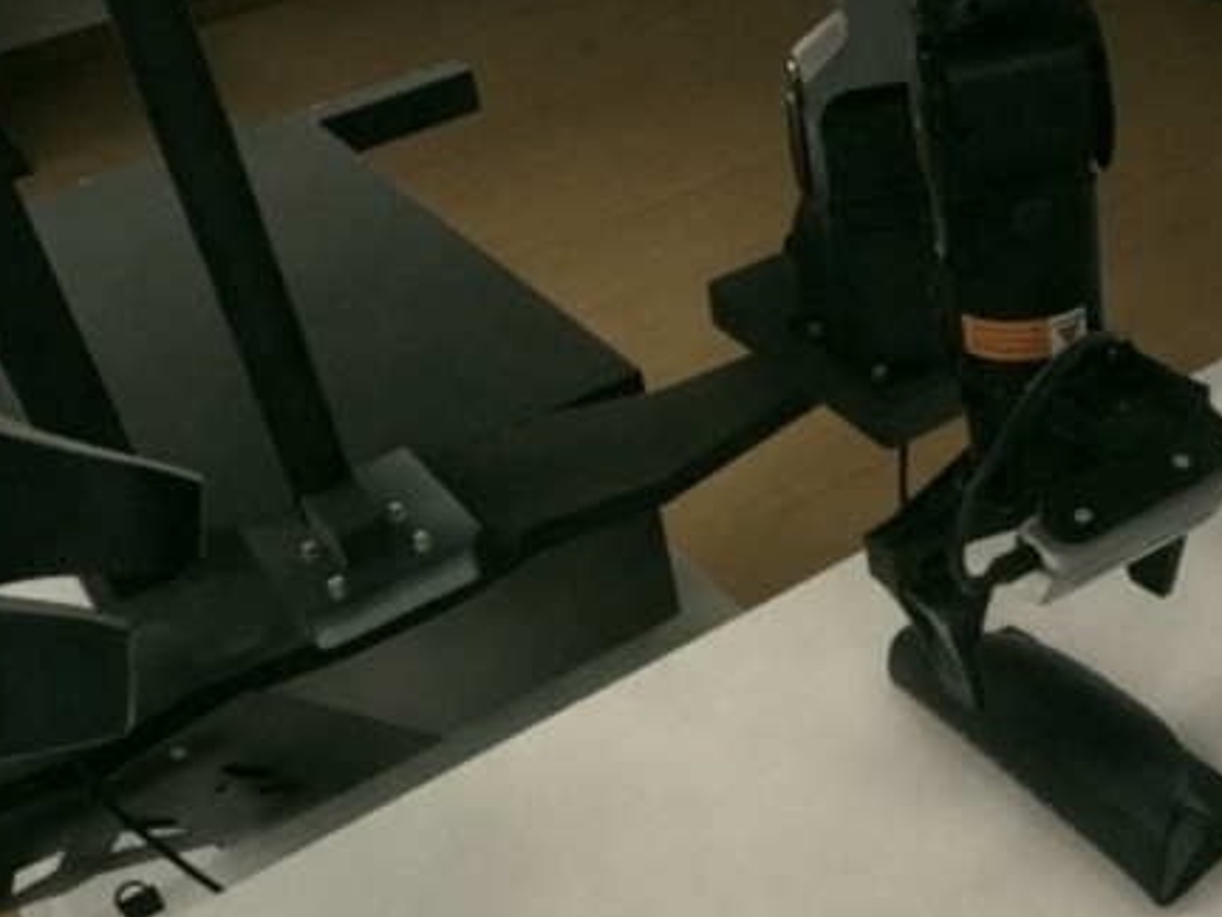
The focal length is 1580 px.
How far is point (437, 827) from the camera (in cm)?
72.7
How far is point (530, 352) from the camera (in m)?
1.020
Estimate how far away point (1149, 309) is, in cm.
246.5
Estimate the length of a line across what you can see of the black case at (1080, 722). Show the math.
Physical size ≈ 6.4 cm
Endpoints: (1024, 791), (1114, 683)
Size in pixels = √((1114 - 1024)² + (791 - 683)²) = 141 px
